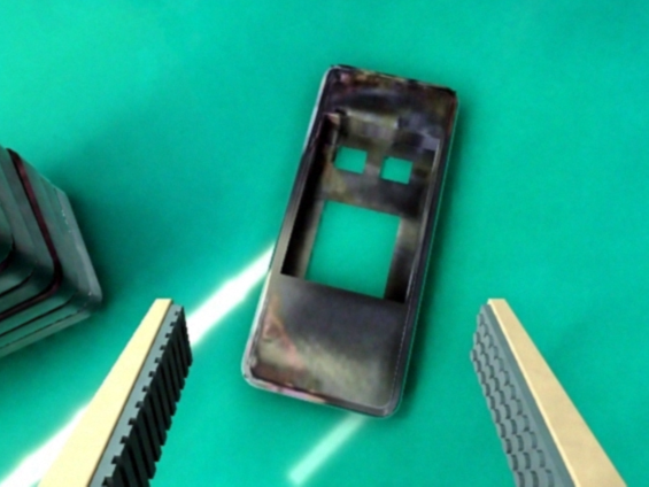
Comparing the dark rectangular housing at [352, 356] with the point at [110, 60], the fingertips are nearer to the dark rectangular housing at [352, 356].
Measured against the claw, the point at [137, 192] lies left.
In the gripper frame, the vertical correction needed to align with the point at [137, 192] is 5 mm up.
